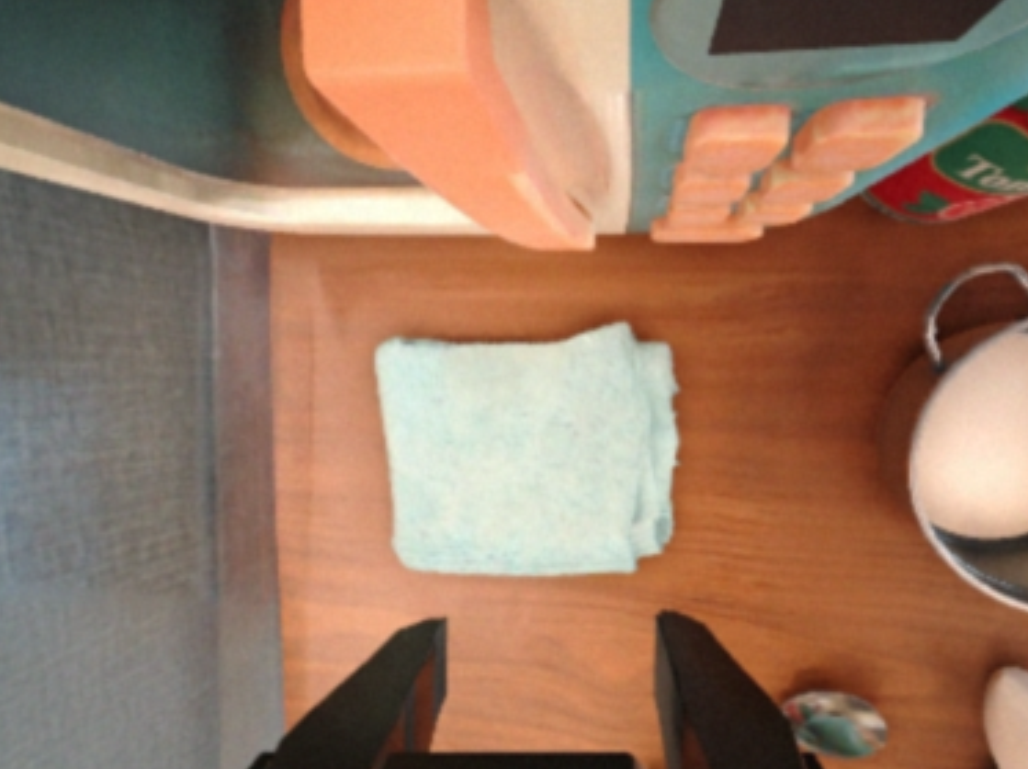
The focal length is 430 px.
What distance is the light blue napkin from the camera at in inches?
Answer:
7.0 inches
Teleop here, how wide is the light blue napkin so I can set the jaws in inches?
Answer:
4.8 inches
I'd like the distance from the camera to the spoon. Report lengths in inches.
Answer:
6.7 inches
